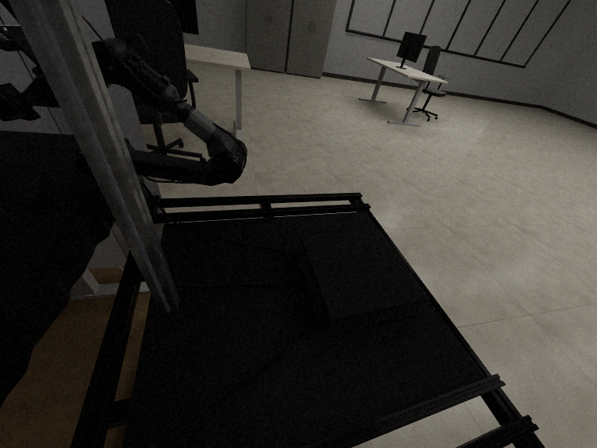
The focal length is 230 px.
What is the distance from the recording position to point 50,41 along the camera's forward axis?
0.579ft

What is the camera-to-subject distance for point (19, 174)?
0.596 m

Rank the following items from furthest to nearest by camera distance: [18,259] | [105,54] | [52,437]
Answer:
[52,437] > [18,259] > [105,54]

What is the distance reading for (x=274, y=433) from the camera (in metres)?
0.356

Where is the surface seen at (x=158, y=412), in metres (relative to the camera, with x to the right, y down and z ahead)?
(-0.212, 0.284, 0.352)

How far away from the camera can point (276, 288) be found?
539 millimetres

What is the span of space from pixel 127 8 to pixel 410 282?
71.17 inches

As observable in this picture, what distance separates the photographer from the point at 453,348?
19.79 inches

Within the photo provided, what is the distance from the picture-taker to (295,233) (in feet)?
2.238

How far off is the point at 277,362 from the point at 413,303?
30.2cm

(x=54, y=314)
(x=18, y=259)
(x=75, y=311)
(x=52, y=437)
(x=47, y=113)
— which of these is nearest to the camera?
(x=18, y=259)

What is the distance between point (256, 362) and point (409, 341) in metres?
0.321

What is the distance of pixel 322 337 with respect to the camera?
18.70 inches

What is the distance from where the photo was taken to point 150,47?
1353 millimetres

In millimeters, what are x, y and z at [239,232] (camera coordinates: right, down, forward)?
(-165, 25, 649)

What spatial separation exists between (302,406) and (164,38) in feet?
6.098

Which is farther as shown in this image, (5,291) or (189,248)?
(189,248)

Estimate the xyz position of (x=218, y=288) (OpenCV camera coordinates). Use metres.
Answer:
(-0.176, 0.143, 0.516)

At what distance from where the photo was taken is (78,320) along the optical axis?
3.431 ft

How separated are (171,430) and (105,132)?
0.406 m

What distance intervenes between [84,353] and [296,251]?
3.437 feet

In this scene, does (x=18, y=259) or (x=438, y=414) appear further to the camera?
(x=438, y=414)

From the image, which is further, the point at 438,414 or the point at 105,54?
the point at 438,414
